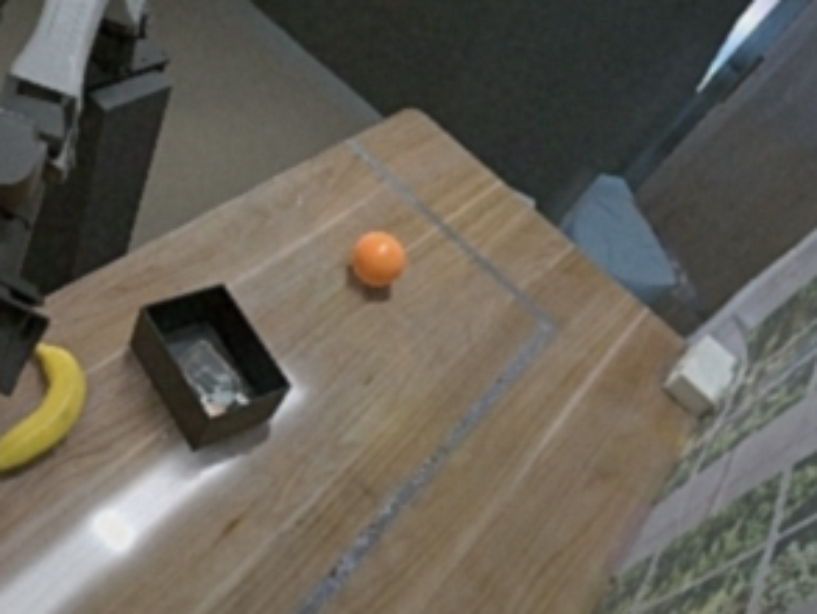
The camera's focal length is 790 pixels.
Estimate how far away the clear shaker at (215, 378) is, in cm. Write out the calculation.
Real span ≈ 8.0 cm
Endpoints: (187, 350), (235, 398)
Span in the image = √((235 − 187)² + (398 − 350)²) = 68 px
Depth = focal length × real span ÷ span in the image = 790 × 8.0 ÷ 68 = 92.9 cm
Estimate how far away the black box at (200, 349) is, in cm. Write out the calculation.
Real span ≈ 18.0 cm
Endpoints: (170, 298), (248, 429)
Span in the image = √((248 − 170)² + (429 − 298)²) = 152 px
Depth = focal length × real span ÷ span in the image = 790 × 18.0 ÷ 152 = 93.6 cm
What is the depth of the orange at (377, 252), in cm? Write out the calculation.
Real span ≈ 7.5 cm
Endpoints: (377, 231), (377, 284)
Span in the image = 284 − 231 = 53 px
Depth = focal length × real span ÷ span in the image = 790 × 7.5 ÷ 53 = 111.8 cm
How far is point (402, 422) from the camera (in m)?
1.046
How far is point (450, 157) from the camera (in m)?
1.438
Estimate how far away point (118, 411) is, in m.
0.902
